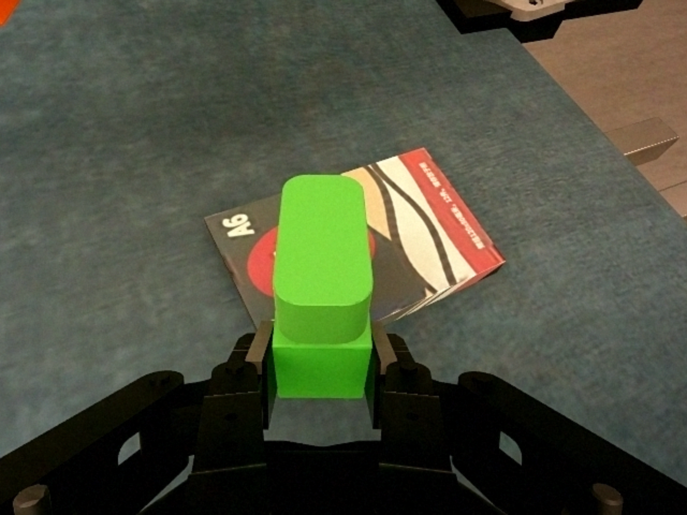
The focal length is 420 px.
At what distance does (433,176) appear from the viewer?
0.280m

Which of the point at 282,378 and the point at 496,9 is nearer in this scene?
the point at 282,378

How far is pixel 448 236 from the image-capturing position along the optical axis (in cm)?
25.8

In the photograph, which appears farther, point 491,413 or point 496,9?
point 496,9

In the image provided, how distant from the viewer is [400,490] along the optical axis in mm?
62

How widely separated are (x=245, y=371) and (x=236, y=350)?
2.6cm

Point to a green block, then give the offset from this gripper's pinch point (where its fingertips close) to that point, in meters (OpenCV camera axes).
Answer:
(310,307), offset (-0.001, -0.021, -0.038)

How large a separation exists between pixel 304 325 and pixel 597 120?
5.524ft

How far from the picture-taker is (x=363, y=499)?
2.80 inches

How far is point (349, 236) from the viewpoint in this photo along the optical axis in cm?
13.4

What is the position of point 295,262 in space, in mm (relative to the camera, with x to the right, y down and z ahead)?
(-14, 1, 125)

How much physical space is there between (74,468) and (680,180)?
1.726 m

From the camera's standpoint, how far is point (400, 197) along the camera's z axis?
269 mm

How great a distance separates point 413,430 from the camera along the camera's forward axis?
8.0 centimetres

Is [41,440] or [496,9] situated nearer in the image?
[41,440]

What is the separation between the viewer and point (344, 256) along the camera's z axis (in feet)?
0.418

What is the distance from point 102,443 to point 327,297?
0.061m

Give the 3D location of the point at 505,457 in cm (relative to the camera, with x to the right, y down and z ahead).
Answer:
(4.2, 5.2, 11.1)
